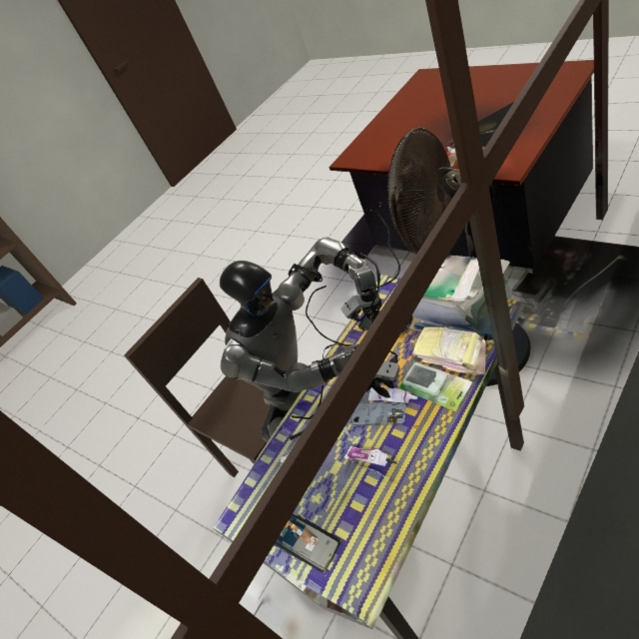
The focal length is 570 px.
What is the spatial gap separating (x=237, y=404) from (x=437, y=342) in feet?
3.158

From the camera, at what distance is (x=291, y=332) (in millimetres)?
1696

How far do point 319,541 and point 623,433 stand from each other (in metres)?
1.371

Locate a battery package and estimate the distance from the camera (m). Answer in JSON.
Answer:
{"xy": [439, 383], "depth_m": 1.655}

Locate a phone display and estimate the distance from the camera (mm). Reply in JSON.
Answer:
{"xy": [292, 551], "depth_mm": 1463}

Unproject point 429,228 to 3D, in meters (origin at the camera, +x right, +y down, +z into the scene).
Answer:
(0.377, -0.312, 1.953)

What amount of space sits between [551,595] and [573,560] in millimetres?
142

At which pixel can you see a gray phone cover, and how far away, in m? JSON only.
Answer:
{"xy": [360, 415], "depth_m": 1.684}

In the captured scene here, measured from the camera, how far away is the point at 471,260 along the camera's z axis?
1.802m

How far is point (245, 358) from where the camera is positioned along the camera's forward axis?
1554 mm

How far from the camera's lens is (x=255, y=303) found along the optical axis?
1.521 metres

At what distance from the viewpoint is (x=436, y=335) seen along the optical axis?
1.746m

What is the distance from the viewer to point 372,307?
5.535 ft

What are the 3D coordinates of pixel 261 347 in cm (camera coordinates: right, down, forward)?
(-16.4, 8.0, 160.9)

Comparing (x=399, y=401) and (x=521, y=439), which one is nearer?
(x=399, y=401)

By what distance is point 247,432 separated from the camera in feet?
7.264

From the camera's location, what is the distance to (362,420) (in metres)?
1.669

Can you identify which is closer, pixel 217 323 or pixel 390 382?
pixel 390 382

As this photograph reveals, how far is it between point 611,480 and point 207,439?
1.591 m

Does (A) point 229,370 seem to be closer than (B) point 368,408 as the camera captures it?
Yes
